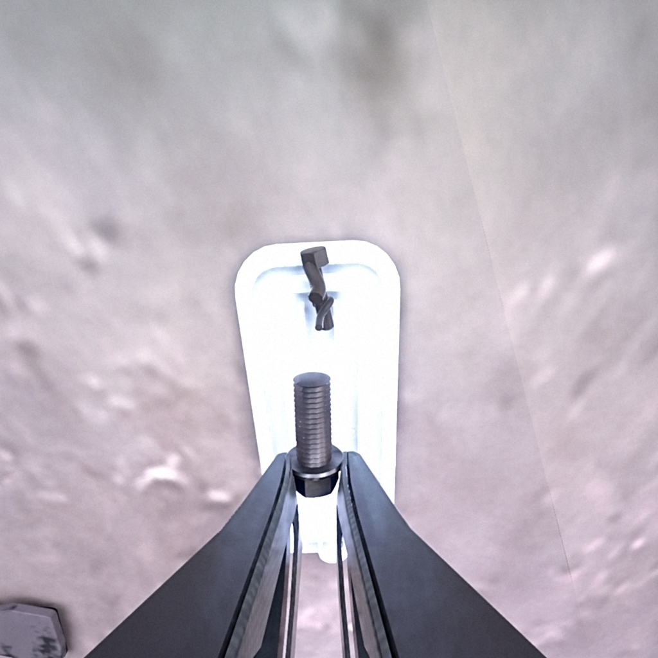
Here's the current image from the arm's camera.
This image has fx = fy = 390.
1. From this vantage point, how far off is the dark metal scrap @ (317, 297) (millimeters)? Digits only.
85
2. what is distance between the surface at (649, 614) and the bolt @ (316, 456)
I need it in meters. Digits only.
0.193
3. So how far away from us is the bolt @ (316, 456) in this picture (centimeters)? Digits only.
8.8
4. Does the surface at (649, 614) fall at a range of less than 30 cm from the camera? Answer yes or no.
Yes.
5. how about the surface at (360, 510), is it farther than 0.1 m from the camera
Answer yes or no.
No.
